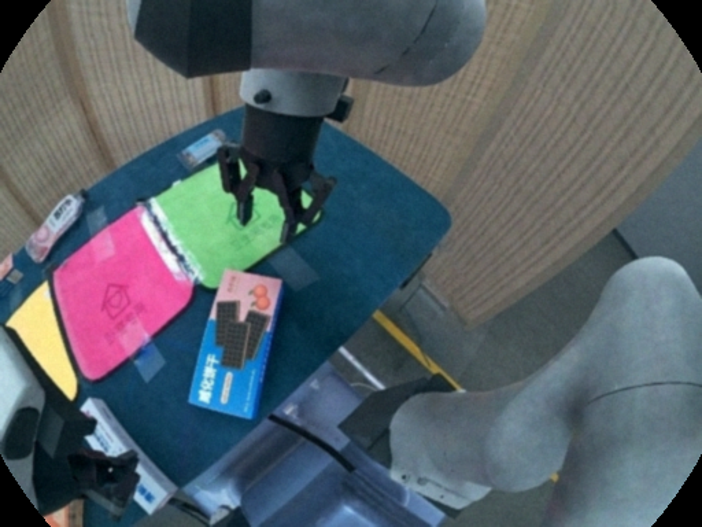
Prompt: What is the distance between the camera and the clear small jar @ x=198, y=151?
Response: approximately 20.8 in

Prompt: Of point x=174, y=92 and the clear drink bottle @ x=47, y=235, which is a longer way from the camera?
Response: point x=174, y=92

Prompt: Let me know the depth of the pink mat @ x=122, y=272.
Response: approximately 15.6 in

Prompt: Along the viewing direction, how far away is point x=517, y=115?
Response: approximately 25.3 in

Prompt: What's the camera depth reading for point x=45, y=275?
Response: approximately 13.3 in

